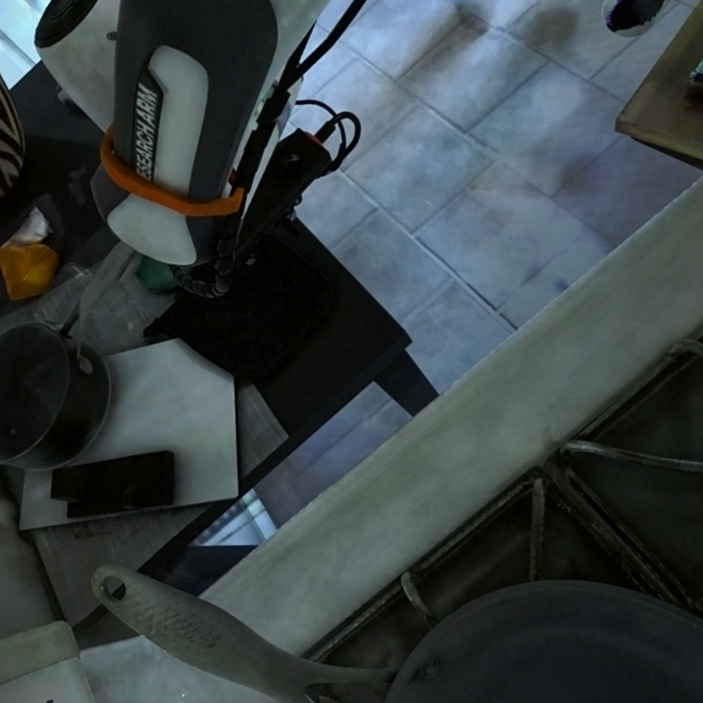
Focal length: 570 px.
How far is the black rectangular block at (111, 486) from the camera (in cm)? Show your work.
True size: about 13.6 cm
Edge pixels: (50, 496), (174, 476)
Size in pixels = sqrt((174 - 50)^2 + (496 - 476)^2) = 126 px
Distance = focal length * true size / size in pixels = 570 * 13.6 / 126 = 61.5 cm
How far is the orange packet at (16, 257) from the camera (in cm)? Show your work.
True size: about 7.5 cm
Edge pixels: (0, 263), (48, 247)
Size in pixels = sqrt((48 - 0)^2 + (263 - 247)^2) = 51 px
Distance = focal length * true size / size in pixels = 570 * 7.5 / 51 = 83.8 cm
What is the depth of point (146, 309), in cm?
75.1
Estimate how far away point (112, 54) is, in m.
0.38
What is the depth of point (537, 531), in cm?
32.5
